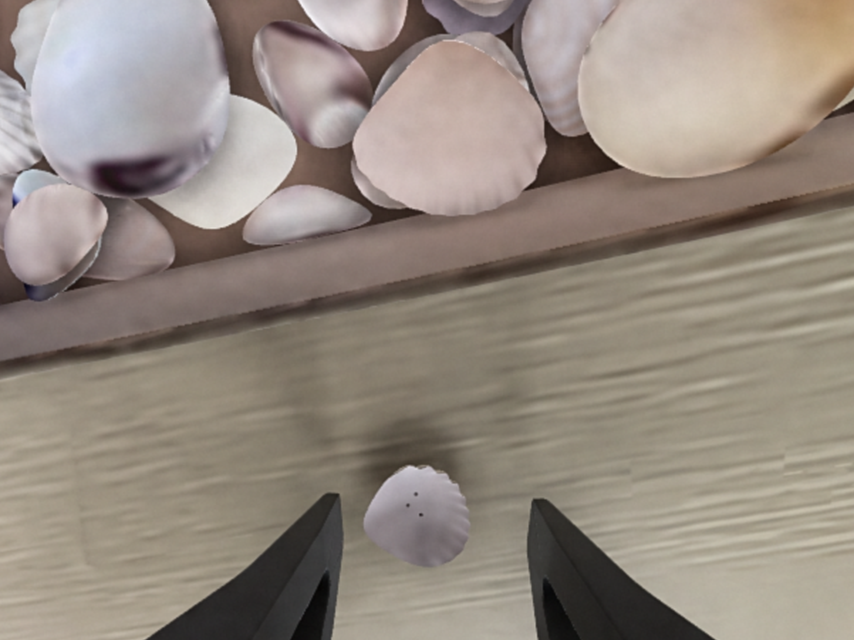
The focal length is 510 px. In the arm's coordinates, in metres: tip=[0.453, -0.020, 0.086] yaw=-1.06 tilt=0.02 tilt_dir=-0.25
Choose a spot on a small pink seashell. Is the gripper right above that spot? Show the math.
Small pink seashell: at (429, 515)
Going straight down, the gripper lands at: (433, 491)
Gap right in the picture ≈ -0.001 m
Gap up in the picture ≈ -0.008 m
Picture right, in the arm's axes = (cos(yaw), sin(yaw)) = (cos(-1.06), sin(-1.06)) = (0.489, -0.872)
Picture up, in the arm's axes = (-sin(yaw), cos(yaw)) = (0.872, 0.489)
Move = gap right × picture right + gap up × picture up = -0.001 × (0.489, -0.872) + (-0.008) × (0.872, 0.489) = (-0.007, -0.003) m
New position = tip + move = (0.453, -0.020) + (-0.007, -0.003) = (0.446, -0.023) m
Length of the move = √((-0.007)² + (-0.003)²) = 0.008 m
Lined up (within 0.02 m)? 0.008 < 0.02, so yes
